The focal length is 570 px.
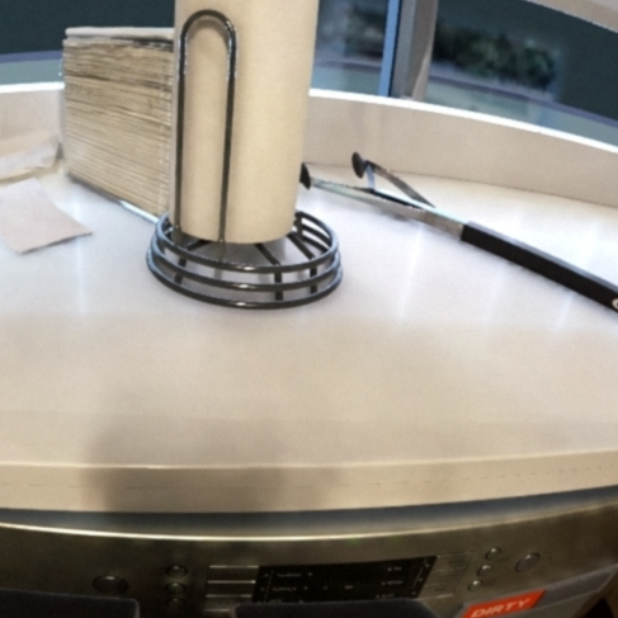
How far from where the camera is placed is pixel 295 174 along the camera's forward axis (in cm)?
43.3

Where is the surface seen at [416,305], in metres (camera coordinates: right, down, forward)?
(0.091, -0.004, 0.478)

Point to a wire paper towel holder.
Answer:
[239,268]

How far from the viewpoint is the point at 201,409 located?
1.051ft

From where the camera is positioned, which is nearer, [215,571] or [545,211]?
[215,571]

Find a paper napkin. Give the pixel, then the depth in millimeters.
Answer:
(17, 217), 527 millimeters

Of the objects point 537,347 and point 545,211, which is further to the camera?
point 545,211

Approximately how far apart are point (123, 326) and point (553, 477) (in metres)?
0.31

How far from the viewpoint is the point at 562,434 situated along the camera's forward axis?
35.6 cm

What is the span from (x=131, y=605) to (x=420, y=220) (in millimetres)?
639

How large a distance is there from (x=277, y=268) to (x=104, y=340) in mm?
136

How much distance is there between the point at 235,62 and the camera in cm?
34.8

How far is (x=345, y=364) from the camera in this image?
38.4 centimetres

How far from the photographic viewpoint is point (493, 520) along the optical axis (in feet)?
1.12

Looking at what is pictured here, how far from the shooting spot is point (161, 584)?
312 mm

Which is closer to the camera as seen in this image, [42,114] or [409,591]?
[409,591]

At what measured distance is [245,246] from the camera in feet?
1.74

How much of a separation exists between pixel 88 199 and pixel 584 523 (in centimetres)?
57.3

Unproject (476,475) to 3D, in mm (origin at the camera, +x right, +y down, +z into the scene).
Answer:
(104, 97, 329)
